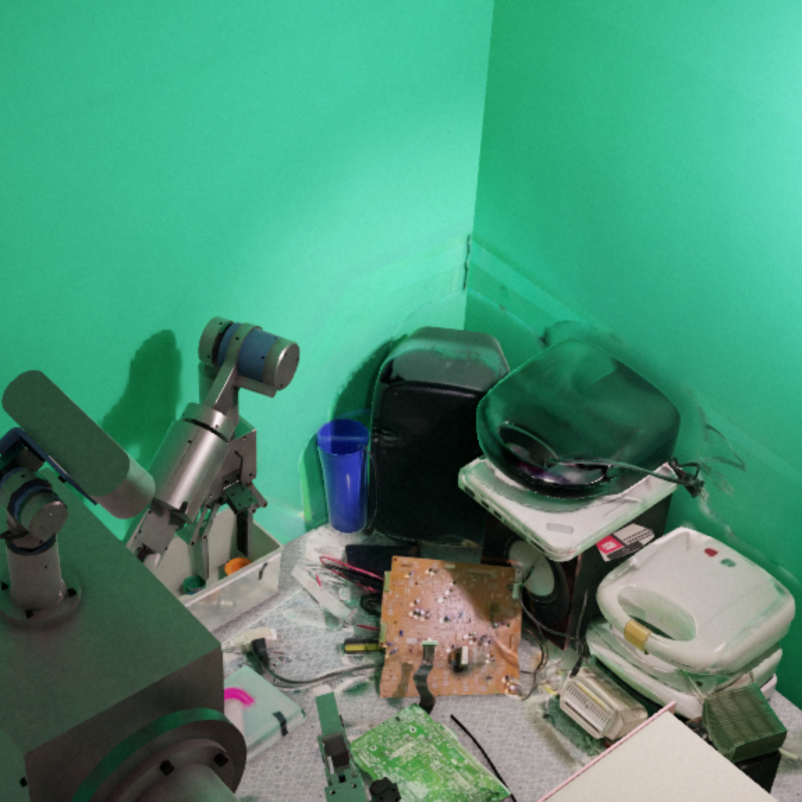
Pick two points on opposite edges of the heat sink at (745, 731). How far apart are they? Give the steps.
Physical span ≈ 8.1 cm
Edge pixels: (734, 689), (753, 757)
Span in the image = √((753 − 734)² + (757 − 689)²) = 71 px
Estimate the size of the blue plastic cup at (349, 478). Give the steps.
Physical span ≈ 16.5 cm
Edge pixels: (340, 419), (357, 531)
Span in the image = √((357 − 340)² + (531 − 419)²) = 113 px
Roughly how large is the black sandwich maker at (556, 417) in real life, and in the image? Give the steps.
Physical span ≈ 25.5 cm
Edge pixels: (476, 416), (680, 420)
Span in the image = √((680 − 476)² + (420 − 416)²) = 204 px
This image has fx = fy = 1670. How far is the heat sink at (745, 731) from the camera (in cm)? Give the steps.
Depth = focal length × physical span ÷ span in the image = 1670 × 8.1 ÷ 71 = 190.5 cm
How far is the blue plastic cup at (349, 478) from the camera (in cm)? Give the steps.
Depth = focal length × physical span ÷ span in the image = 1670 × 16.5 ÷ 113 = 243.8 cm
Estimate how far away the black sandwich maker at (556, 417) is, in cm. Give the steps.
Depth = focal length × physical span ÷ span in the image = 1670 × 25.5 ÷ 204 = 208.8 cm
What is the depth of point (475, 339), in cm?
225.5
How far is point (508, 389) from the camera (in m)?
2.113
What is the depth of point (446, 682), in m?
2.137
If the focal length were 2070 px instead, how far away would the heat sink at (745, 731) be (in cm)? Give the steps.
Depth = focal length × physical span ÷ span in the image = 2070 × 8.1 ÷ 71 = 236.2 cm
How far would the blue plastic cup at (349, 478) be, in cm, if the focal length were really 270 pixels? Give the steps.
Depth = focal length × physical span ÷ span in the image = 270 × 16.5 ÷ 113 = 39.4 cm
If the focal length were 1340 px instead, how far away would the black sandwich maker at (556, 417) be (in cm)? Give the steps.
Depth = focal length × physical span ÷ span in the image = 1340 × 25.5 ÷ 204 = 167.5 cm
